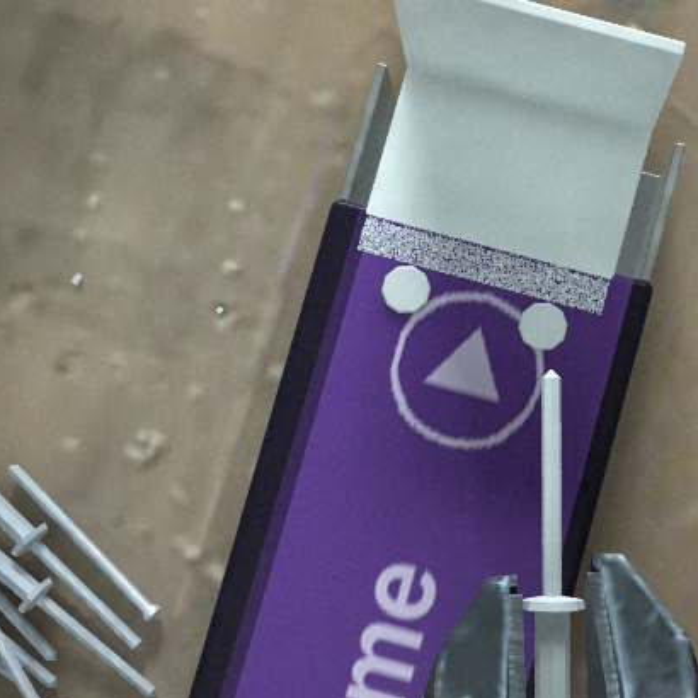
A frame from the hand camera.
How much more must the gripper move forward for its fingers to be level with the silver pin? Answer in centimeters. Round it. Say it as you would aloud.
five centimetres

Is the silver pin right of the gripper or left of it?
left

